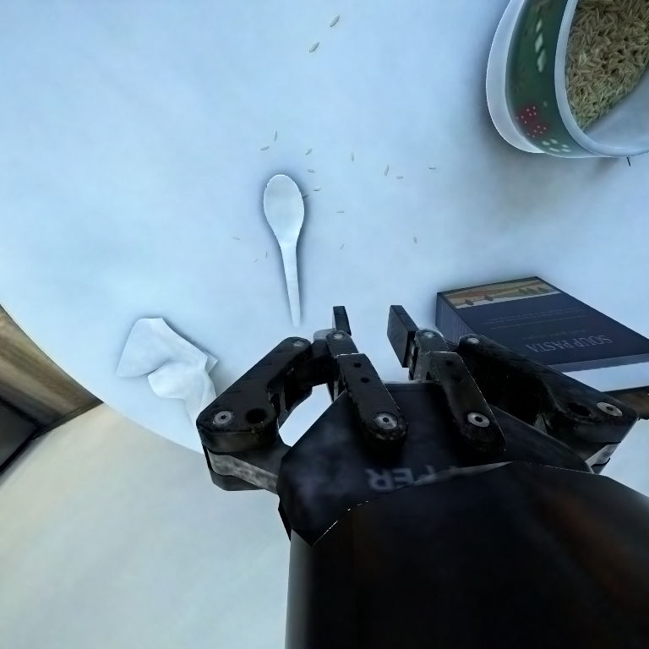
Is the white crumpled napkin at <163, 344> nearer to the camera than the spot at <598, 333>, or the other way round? The spot at <598, 333>
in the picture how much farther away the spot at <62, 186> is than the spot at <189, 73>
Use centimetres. 3cm
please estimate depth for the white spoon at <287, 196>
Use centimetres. 24cm
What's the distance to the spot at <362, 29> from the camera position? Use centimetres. 19cm
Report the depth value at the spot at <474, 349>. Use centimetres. 12cm
